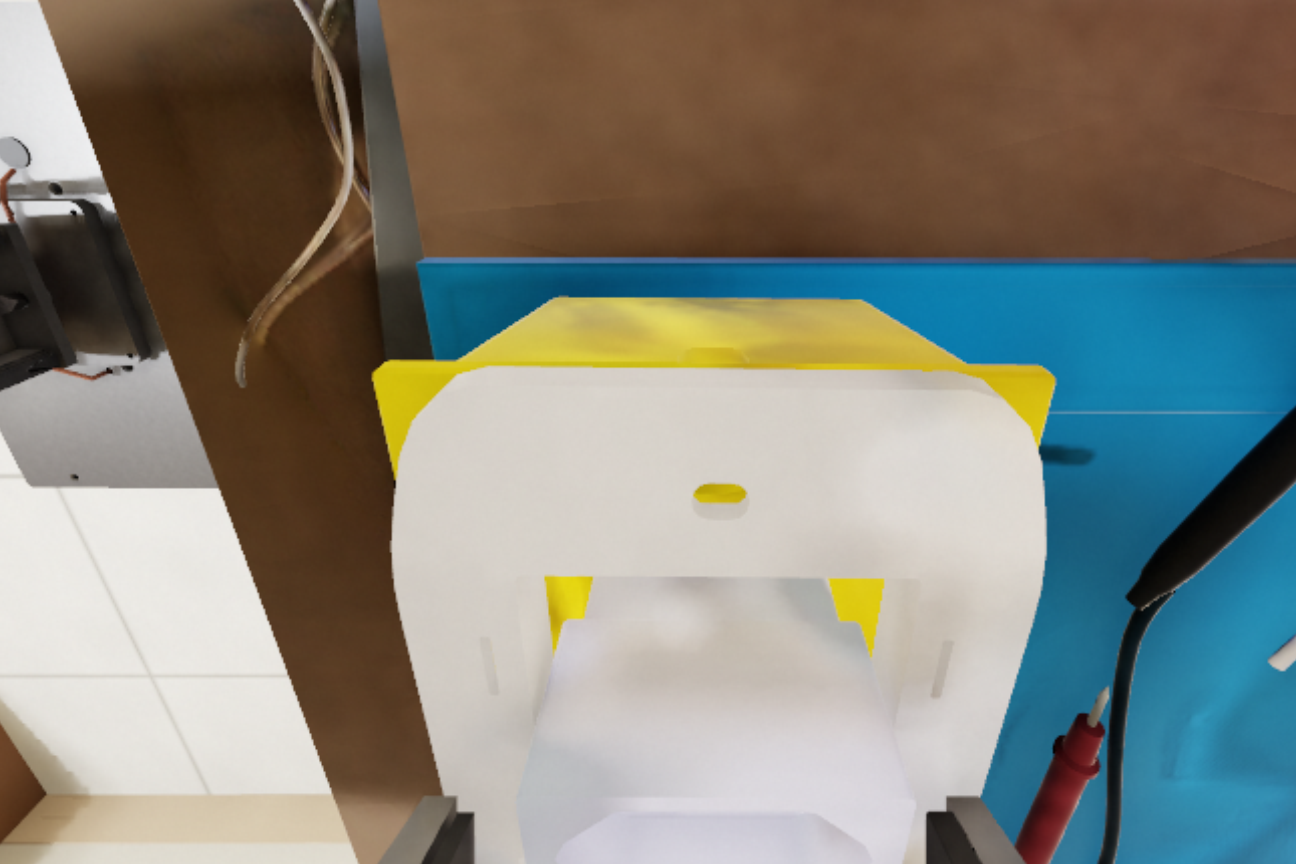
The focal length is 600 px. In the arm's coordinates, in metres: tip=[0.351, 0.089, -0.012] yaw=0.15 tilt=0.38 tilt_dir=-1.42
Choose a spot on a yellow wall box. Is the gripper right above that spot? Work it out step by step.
Yellow wall box: pixel (734, 330)
Where the gripper would land: (701, 809)
Error right in the picture ≈ 0.004 m
Error up in the picture ≈ 0.055 m
Picture right, in the arm's axes = (cos(yaw), sin(yaw)) = (cos(0.15), sin(0.15)) = (0.989, 0.149)
Picture up, in the arm's axes = (-sin(yaw), cos(yaw)) = (-0.149, 0.989)
Move = error right × picture right + error up × picture up = 0.004 × (0.989, 0.149) + 0.055 × (-0.149, 0.989) = (-0.004, 0.055) m
New position = tip + move = (0.351, 0.089) + (-0.004, 0.055) = (0.347, 0.144) m
Distance to move = √((-0.004)² + 0.055²) = 0.055 m
Lined up (within 0.02 m)? 0.055 ≥ 0.02, so no
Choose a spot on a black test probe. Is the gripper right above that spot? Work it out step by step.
Black test probe: pixel (1248, 491)
Where the gripper would land: (701, 809)
Error right in the picture ≈ 0.103 m
Error up in the picture ≈ 0.017 m
Picture right, in the arm's axes = (cos(yaw), sin(yaw)) = (cos(0.15), sin(0.15)) = (0.989, 0.149)
Picture up, in the arm's axes = (-sin(yaw), cos(yaw)) = (-0.149, 0.989)
Move = error right × picture right + error up × picture up = 0.103 × (0.989, 0.149) + 0.017 × (-0.149, 0.989) = (0.099, 0.032) m
New position = tip + move = (0.351, 0.089) + (0.099, 0.032) = (0.450, 0.121) m
Distance to move = √(0.099² + 0.032²) = 0.104 m
Lined up (within 0.02 m)? 0.104 ≥ 0.02, so no
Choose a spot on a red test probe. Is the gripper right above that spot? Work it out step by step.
Red test probe: pixel (1069, 784)
Where the gripper would land: (701, 809)
Error right in the picture ≈ 0.088 m
Error up in the picture ≈ -0.067 m (measured in the arm's xy plane; from this camera angle, the point appears above the landing spot)
Picture right, in the arm's axes = (cos(yaw), sin(yaw)) = (cos(0.15), sin(0.15)) = (0.989, 0.149)
Picture up, in the arm's axes = (-sin(yaw), cos(yaw)) = (-0.149, 0.989)
Move = error right × picture right + error up × picture up = 0.088 × (0.989, 0.149) + (-0.067) × (-0.149, 0.989) = (0.097, -0.053) m
New position = tip + move = (0.351, 0.089) + (0.097, -0.053) = (0.448, 0.036) m
Distance to move = √(0.097² + (-0.053)²) = 0.111 m
Lined up (within 0.02 m)? 0.111 ≥ 0.02, so no
